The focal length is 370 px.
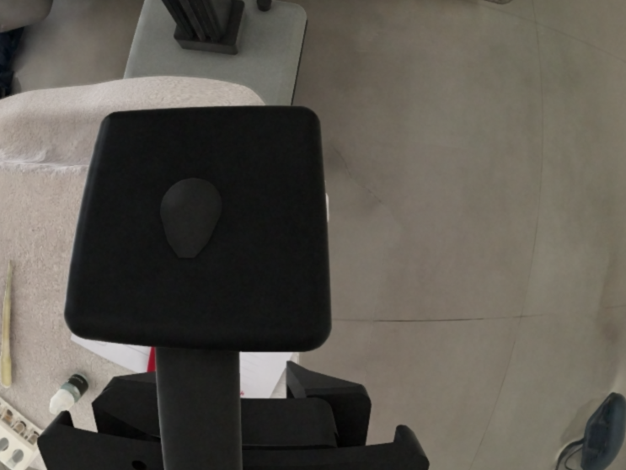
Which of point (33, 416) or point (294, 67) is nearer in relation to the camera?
point (33, 416)

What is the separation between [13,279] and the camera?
0.279 metres

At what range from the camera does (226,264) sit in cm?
5.0

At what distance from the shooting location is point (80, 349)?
0.975 feet

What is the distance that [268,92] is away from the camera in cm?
86.9

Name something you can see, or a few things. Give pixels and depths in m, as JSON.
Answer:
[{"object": "yellowish pipette", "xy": [4, 372], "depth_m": 0.278}]

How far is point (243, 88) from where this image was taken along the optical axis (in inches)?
17.02

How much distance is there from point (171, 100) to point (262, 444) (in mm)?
394

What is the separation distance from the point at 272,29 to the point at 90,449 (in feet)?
3.194

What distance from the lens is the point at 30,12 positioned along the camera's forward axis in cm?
70.7

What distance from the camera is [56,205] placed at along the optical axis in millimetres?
275

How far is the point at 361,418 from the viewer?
105 mm

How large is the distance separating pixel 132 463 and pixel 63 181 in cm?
29.4

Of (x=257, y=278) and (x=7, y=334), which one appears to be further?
(x=7, y=334)

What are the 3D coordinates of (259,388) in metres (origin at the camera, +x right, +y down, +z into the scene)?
(-0.046, 0.142, 0.313)

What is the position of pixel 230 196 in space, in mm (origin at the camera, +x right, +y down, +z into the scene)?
(-12, -6, 53)

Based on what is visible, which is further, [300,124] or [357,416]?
[357,416]
